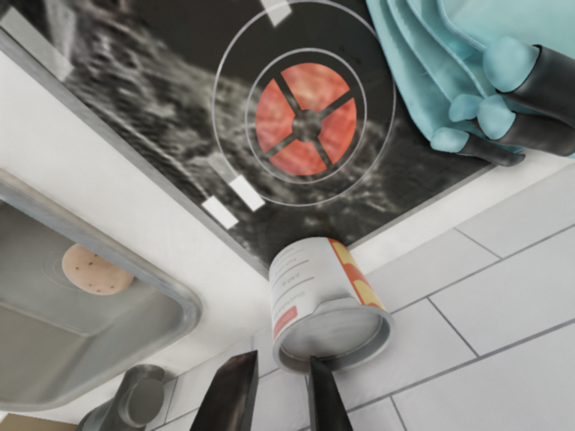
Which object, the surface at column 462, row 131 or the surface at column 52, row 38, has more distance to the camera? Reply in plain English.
The surface at column 462, row 131 is further.
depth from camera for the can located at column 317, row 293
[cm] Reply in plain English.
9.7 centimeters from the camera.
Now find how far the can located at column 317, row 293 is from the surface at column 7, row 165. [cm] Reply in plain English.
16.2 centimeters or so.
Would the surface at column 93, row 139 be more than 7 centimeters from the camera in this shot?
Yes
